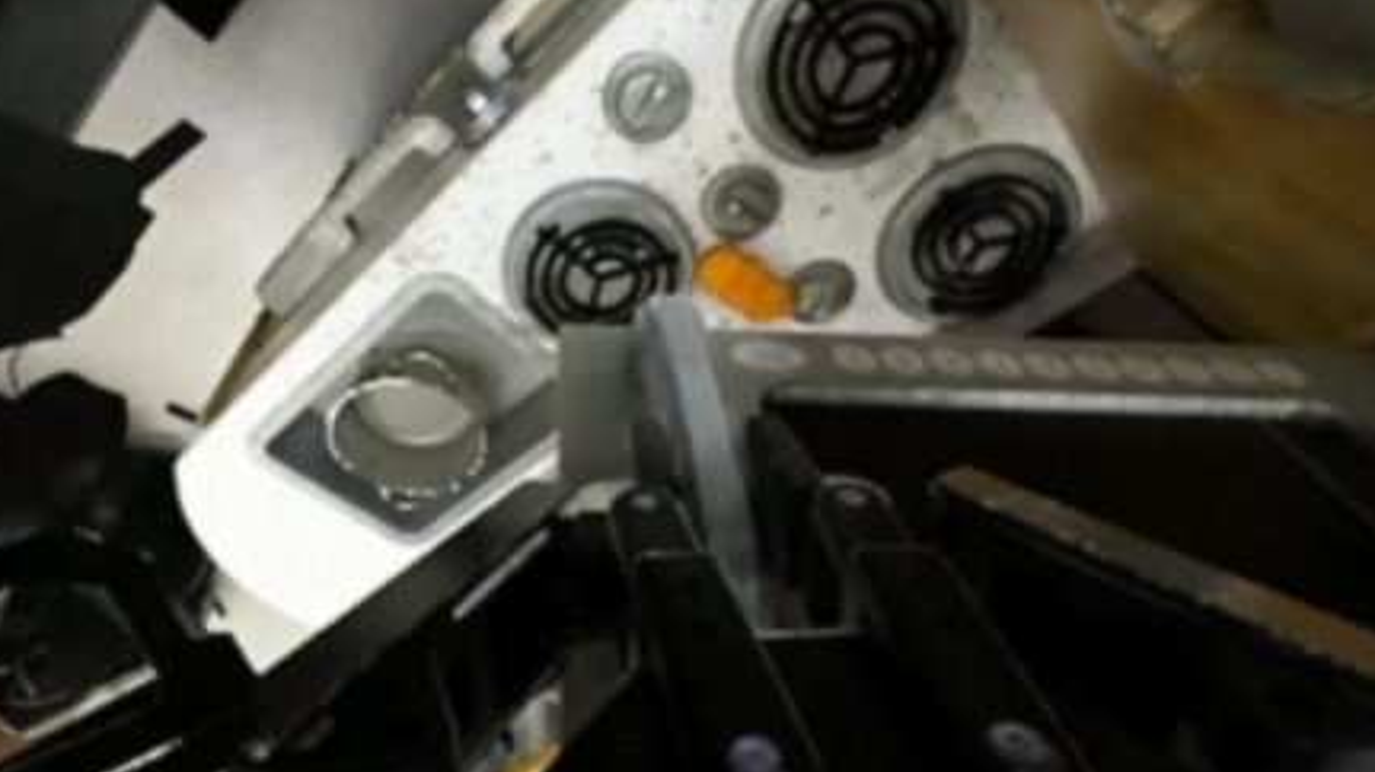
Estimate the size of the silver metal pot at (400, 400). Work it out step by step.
Real size ≈ 13.4 cm
Edge pixels: (352, 376), (476, 472)
Size in pixels = √((476 − 352)² + (472 − 376)²) = 157 px
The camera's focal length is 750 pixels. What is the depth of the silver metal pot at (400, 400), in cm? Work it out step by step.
Distance = focal length × real size / size in pixels = 750 × 13.4 / 157 = 64.0 cm
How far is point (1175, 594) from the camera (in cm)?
9.7
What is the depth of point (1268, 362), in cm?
25.9
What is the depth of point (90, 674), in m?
1.162
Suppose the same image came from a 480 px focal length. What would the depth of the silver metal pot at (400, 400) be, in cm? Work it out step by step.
Distance = focal length × real size / size in pixels = 480 × 13.4 / 157 = 41.0 cm
